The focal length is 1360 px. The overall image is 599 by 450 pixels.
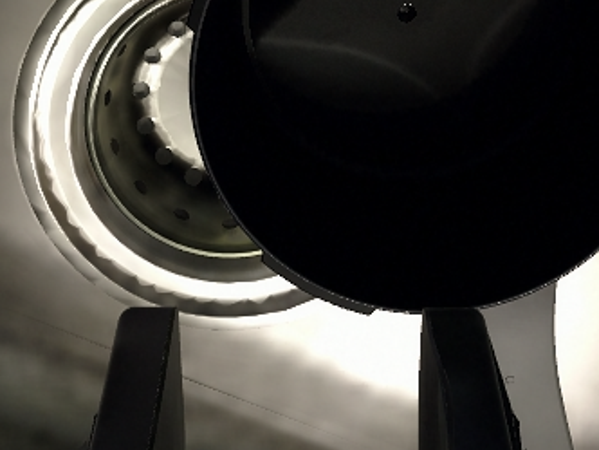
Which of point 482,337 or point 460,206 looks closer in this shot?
point 482,337

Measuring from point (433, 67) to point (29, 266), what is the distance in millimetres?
132

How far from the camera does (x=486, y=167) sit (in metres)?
0.391

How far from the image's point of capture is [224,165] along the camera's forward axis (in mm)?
327

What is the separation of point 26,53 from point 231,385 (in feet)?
0.388

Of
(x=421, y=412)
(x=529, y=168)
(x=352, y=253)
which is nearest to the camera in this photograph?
(x=421, y=412)

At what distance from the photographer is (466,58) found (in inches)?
15.00

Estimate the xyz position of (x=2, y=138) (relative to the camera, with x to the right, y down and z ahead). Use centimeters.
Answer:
(-8.5, -2.5, 38.6)

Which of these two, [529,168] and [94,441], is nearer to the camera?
[94,441]

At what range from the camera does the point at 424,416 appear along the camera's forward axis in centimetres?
15.1

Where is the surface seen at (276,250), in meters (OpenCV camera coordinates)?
(-0.005, 0.006, 0.323)

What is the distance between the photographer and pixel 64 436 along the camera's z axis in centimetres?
40.6

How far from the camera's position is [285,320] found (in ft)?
1.348

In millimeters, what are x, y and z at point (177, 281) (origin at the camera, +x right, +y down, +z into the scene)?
(-37, 17, 407)

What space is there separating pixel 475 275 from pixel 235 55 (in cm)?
9.4

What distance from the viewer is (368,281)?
337 mm

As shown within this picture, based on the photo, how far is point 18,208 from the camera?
1.293 feet

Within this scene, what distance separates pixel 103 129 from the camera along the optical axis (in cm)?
40.2

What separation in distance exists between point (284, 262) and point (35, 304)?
4.45 inches

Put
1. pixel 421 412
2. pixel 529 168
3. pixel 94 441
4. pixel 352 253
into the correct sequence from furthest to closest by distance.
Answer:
pixel 529 168, pixel 352 253, pixel 421 412, pixel 94 441

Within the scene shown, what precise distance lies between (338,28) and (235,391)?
0.117 metres

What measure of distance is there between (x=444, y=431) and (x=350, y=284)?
19.5cm
